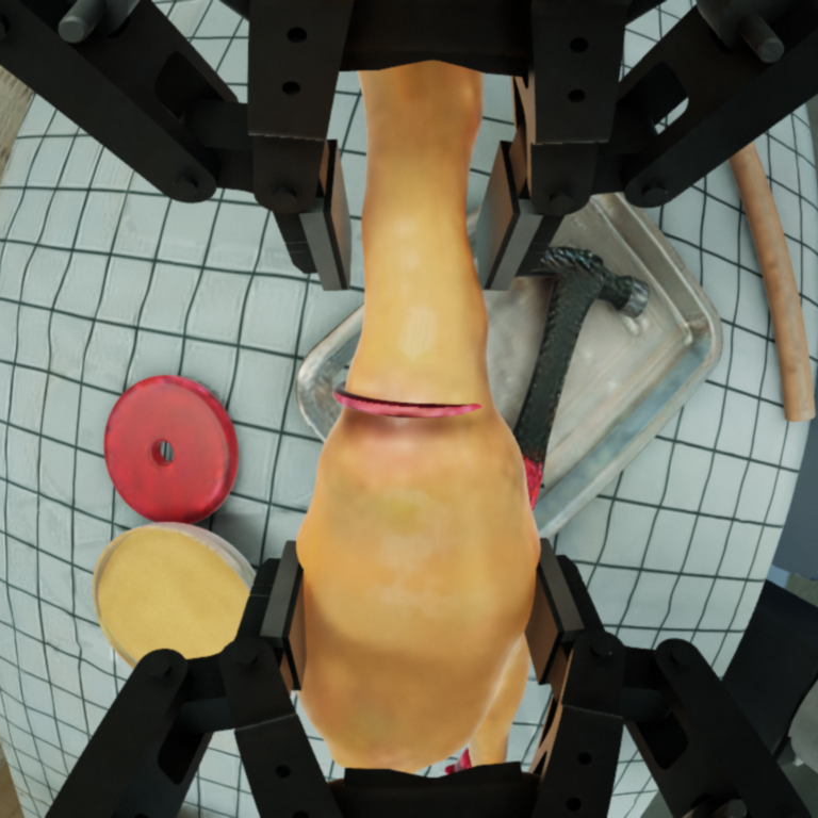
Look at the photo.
[request] Project the fingertip-to-brown wooden stick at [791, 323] vector onto the approach axis: how long is it?
[reply] approximately 165 mm
[request] The red round disc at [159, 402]: how far in front of the fingers, along the direction the hand points?
[reply] approximately 149 mm
[request] Estimate how far the red round disc sits to the left or right of the gripper tips.
[reply] left 151 mm
[request] left shift needed to align gripper with the brown wooden stick? Yes or no?
[reply] no
[request] On the wrist camera, does the arm need to shift up or down to be pointed dead at the brown wooden stick?
[reply] up
